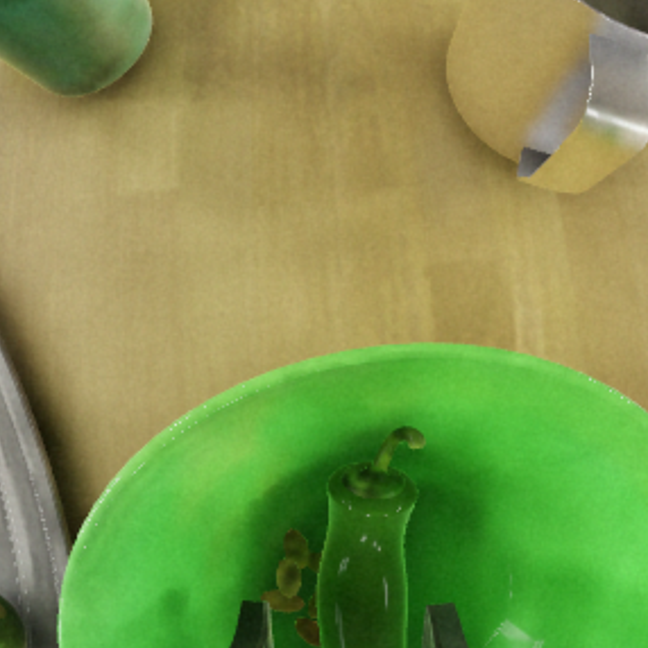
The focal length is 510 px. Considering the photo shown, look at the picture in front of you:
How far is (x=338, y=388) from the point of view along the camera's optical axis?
10.2 centimetres

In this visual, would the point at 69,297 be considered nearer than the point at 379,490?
No

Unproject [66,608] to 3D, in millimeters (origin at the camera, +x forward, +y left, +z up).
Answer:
(90, 56, -63)

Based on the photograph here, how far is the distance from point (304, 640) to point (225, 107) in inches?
7.38

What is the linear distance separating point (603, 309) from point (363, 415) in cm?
9.7

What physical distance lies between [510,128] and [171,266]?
0.119 meters

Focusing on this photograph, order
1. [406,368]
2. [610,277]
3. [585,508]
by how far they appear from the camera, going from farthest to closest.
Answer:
[610,277] → [585,508] → [406,368]

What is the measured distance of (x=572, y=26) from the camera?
8.8 cm

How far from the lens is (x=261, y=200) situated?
6.58 inches

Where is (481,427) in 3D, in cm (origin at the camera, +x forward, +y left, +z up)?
(12.4, -4.0, -2.7)

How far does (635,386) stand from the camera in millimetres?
155

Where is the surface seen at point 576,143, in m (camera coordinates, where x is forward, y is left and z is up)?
(0.097, -0.055, 0.039)

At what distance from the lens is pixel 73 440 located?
0.164 metres

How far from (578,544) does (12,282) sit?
213 millimetres

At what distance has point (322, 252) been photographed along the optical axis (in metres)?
0.165

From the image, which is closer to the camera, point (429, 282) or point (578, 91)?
point (578, 91)

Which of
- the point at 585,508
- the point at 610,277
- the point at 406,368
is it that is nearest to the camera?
the point at 406,368

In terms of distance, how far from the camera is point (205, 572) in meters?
0.134

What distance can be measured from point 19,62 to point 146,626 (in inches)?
7.05

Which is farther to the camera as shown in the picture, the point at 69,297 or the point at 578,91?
the point at 69,297

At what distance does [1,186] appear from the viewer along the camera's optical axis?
6.84 inches

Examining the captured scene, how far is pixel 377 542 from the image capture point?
12.4 cm

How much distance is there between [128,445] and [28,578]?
0.070m
